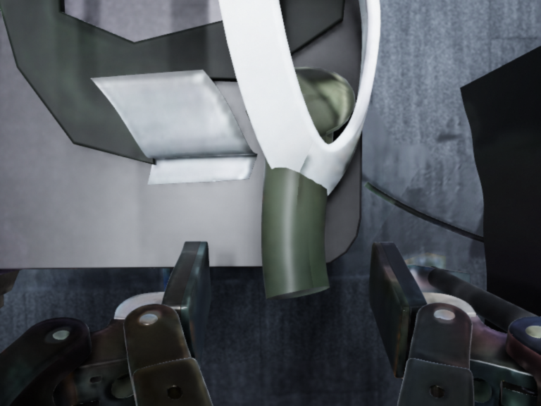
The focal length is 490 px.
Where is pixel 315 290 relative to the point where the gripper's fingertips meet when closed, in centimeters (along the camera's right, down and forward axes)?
(1.2, 1.4, 2.8)

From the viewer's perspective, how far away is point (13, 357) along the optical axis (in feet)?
0.32

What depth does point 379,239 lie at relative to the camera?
3.428 ft

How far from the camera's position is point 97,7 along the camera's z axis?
19.2cm

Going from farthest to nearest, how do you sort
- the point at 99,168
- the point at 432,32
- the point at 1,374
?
the point at 432,32 > the point at 99,168 > the point at 1,374

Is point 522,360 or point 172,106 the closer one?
point 522,360

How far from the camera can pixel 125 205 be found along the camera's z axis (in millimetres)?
195

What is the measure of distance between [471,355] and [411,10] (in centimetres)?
105.0

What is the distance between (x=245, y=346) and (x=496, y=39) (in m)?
0.84

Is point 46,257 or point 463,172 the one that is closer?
point 46,257

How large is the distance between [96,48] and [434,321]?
0.15m

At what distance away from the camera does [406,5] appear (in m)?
1.03

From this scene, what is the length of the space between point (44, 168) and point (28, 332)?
0.345 feet

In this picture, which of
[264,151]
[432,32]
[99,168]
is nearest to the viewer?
[264,151]

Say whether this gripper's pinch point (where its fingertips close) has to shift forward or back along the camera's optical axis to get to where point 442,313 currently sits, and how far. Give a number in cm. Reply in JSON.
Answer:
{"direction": "back", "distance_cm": 4.9}

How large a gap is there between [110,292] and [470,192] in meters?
0.79

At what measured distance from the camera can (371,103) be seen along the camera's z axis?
3.394 feet

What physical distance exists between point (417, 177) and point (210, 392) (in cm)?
63.7

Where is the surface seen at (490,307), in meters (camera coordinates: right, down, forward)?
(0.330, 0.157, 0.737)

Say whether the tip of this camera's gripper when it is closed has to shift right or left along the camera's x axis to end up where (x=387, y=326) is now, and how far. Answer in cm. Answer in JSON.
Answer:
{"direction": "right", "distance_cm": 2.6}

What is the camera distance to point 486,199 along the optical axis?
40.20 inches

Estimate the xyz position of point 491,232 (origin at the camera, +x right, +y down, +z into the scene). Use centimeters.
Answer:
(45.0, 6.0, 100.1)

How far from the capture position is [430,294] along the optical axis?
0.13m

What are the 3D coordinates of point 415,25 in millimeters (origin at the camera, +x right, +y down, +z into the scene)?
(303, -371, 1029)

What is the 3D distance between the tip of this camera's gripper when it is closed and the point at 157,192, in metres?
0.07

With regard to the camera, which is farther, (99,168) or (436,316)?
(99,168)

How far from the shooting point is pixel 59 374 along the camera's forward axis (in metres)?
0.10
